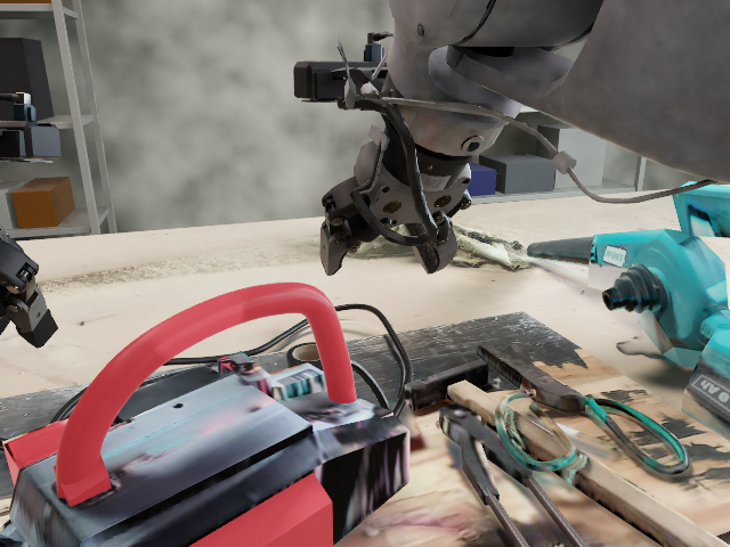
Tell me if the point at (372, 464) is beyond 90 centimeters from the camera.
no
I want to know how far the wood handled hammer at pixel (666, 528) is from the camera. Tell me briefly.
Close to 36.2 centimeters.
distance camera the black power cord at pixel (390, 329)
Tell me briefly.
About 62.9 centimeters from the camera.
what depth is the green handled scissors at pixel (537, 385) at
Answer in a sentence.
The green handled scissors at pixel (537, 385) sit about 52.1 centimeters away.
